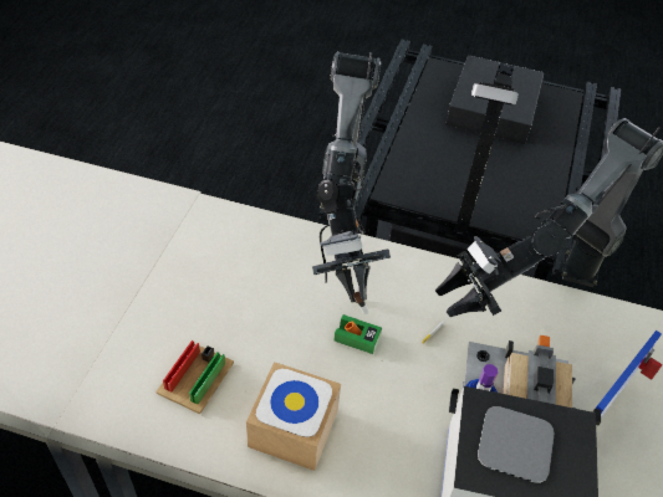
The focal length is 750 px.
camera proximity the black-topped box located at (x=570, y=452) vs point (x=416, y=196): the black-topped box located at (x=570, y=452)
camera-to-point (x=14, y=155) distance: 6.5 feet
d(the grey rounded-square plate located at (x=533, y=442), the rack located at (x=200, y=362)): 2.3 feet
camera depth of point (x=195, y=322): 5.4 feet
lens-to-green block located at (x=352, y=332) distance: 5.3 feet
viewer distance to the rack located at (x=200, y=362): 5.2 feet
